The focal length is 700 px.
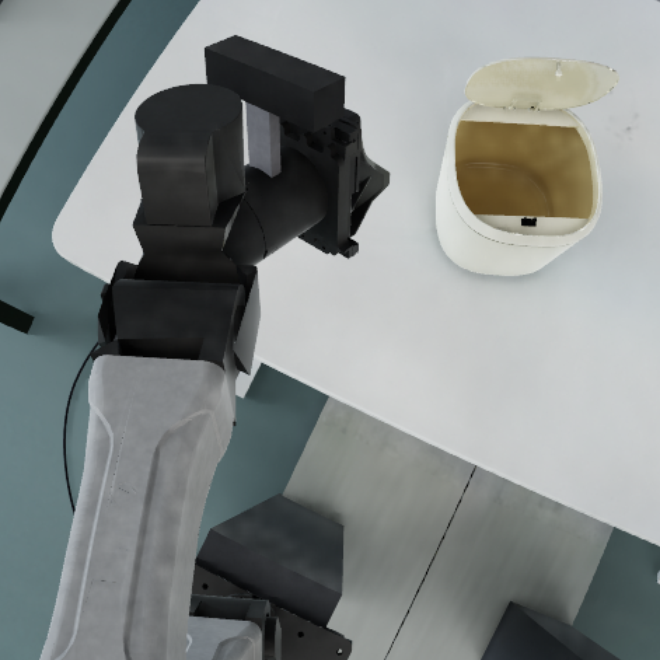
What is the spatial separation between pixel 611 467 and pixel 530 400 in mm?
109

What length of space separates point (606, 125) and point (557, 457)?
37.1 centimetres

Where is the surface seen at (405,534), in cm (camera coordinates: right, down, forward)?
(14.0, 39.4, 130.7)

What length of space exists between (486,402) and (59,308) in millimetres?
1068

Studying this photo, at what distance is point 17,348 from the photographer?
1.42 m

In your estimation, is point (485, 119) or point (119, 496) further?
point (485, 119)

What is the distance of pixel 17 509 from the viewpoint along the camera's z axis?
1.36m

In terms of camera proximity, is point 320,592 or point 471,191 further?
point 471,191

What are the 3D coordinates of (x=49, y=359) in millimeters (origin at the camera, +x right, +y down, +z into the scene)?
(-597, 63, 1414)

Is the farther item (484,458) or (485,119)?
(484,458)

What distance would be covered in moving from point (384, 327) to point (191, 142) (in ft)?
1.26

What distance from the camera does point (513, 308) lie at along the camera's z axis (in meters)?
0.68

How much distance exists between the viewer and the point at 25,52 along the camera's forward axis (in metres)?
0.73

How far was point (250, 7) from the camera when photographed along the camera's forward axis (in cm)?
75.1

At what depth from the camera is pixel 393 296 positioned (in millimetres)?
685

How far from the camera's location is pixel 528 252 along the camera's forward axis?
57.9 cm

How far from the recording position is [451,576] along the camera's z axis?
1.29m

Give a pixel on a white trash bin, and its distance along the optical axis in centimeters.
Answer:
(521,142), 65.6 centimeters
